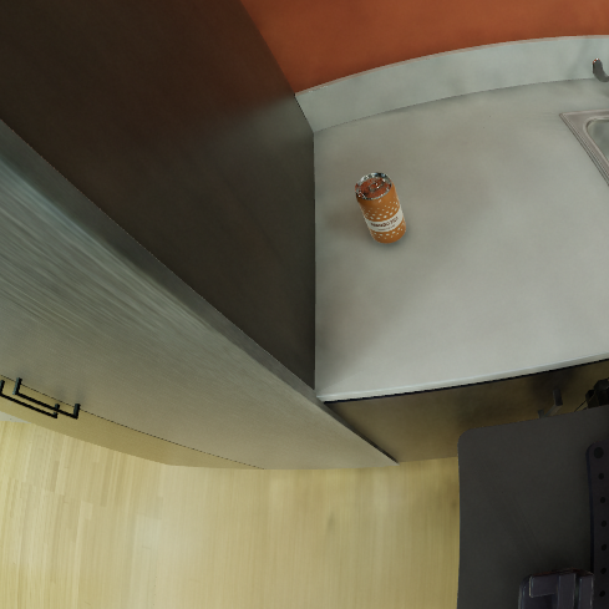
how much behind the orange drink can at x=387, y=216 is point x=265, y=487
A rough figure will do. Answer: 79cm
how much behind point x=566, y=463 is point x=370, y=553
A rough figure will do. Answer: 74cm
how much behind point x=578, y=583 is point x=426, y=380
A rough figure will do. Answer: 24cm
